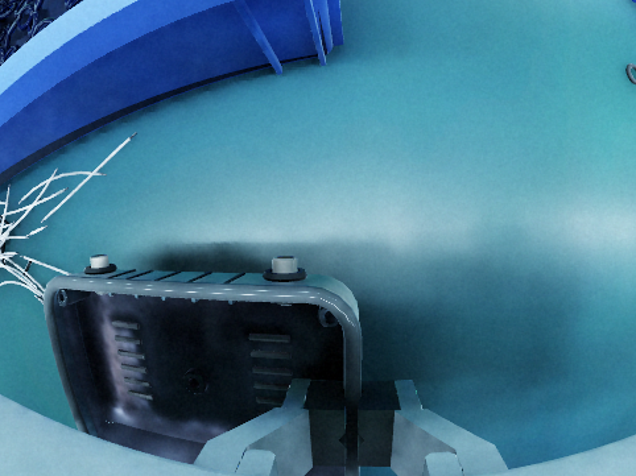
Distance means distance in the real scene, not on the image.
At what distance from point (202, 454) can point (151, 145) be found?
0.116m

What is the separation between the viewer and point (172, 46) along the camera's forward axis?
0.082 meters

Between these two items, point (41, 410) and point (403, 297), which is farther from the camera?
point (41, 410)

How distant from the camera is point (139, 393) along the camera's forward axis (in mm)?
96

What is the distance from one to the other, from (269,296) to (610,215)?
0.445 feet

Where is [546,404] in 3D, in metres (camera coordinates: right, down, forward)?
(0.099, 0.073, 0.110)

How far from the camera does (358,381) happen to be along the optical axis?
0.232 feet

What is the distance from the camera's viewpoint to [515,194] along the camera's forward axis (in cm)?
10.7

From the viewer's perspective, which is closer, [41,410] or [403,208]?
[403,208]

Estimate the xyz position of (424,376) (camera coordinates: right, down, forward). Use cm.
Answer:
(4.0, 5.3, 11.6)

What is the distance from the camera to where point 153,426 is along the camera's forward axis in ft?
0.320

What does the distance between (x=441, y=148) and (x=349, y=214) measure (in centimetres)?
4.0

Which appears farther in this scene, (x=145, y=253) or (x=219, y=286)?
(x=145, y=253)

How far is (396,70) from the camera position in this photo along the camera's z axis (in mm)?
109

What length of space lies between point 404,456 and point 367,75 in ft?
0.387

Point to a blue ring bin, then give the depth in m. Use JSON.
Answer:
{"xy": [159, 40], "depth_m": 0.076}

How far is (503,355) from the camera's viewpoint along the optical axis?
4.39 inches

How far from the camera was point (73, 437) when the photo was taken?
3.8 centimetres
